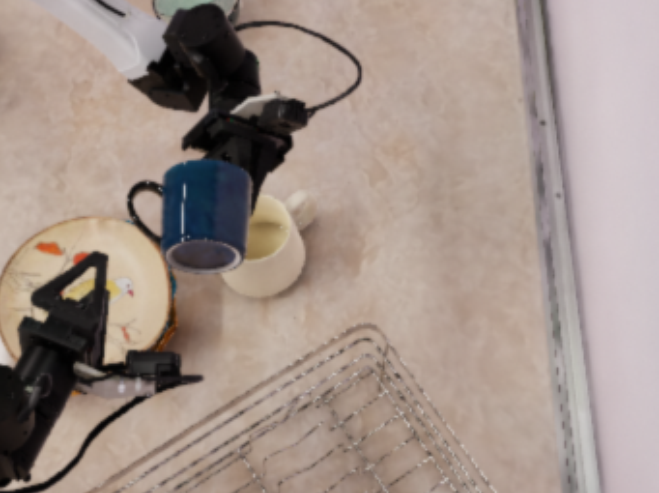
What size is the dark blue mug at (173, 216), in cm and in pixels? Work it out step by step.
True span ≈ 11.7 cm
Edges: (129, 216), (249, 216)
Span in the image = 249 − 129 = 120 px
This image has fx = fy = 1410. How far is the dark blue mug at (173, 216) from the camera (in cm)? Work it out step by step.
Depth = focal length × true span ÷ span in the image = 1410 × 11.7 ÷ 120 = 137.5 cm
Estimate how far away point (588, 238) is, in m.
1.566
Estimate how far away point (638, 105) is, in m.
1.144
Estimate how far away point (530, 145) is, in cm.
179.8
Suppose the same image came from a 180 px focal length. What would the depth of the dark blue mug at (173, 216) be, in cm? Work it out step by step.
Depth = focal length × true span ÷ span in the image = 180 × 11.7 ÷ 120 = 17.6 cm
